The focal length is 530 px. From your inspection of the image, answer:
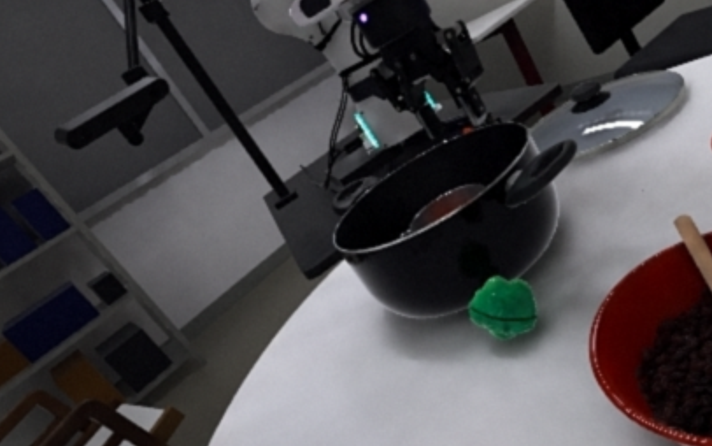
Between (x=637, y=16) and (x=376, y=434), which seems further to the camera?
(x=637, y=16)

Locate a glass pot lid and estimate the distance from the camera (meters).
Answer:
(584, 122), 0.671 meters

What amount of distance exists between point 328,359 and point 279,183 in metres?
0.546

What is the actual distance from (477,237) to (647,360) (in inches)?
7.56

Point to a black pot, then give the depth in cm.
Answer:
(381, 260), 50.0 cm

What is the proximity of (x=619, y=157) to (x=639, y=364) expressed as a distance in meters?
0.362

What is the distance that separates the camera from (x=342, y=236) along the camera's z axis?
2.029ft

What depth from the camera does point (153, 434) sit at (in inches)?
58.93

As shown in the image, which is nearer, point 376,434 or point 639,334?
point 639,334

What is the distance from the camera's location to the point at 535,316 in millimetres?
427

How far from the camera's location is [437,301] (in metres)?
0.500

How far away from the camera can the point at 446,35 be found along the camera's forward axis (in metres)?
0.493

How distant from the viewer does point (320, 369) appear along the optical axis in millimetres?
593

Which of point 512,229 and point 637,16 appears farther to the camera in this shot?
point 637,16

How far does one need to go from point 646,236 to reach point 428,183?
31.0cm

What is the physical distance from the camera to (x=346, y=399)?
514 millimetres

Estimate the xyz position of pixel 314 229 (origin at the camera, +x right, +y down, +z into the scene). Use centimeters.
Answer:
(-7.6, 1.1, 113.8)

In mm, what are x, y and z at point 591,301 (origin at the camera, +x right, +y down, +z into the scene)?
(198, 65, 415)

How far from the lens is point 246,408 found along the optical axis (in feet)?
2.031
